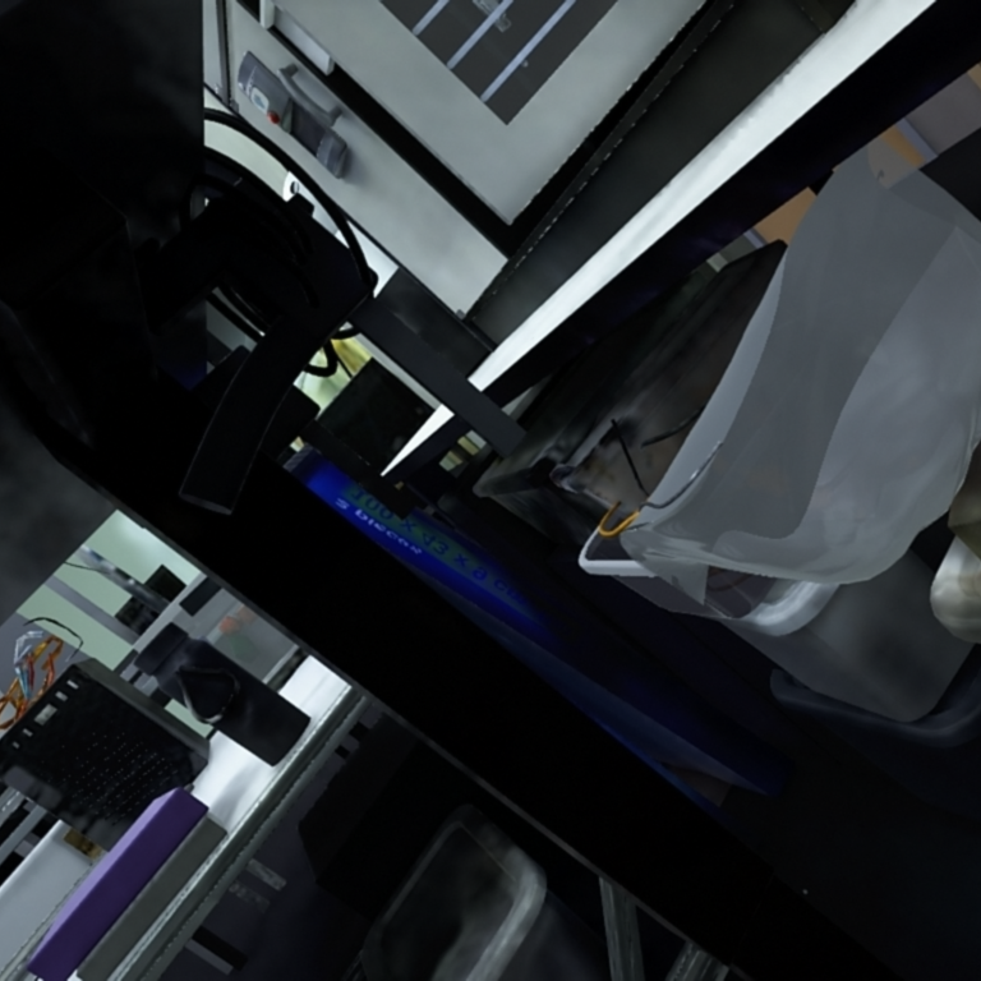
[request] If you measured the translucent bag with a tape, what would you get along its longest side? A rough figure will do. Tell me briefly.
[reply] Somewhere around 0.24 m.
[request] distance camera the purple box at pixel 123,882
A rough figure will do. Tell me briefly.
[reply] Roughly 0.98 m.
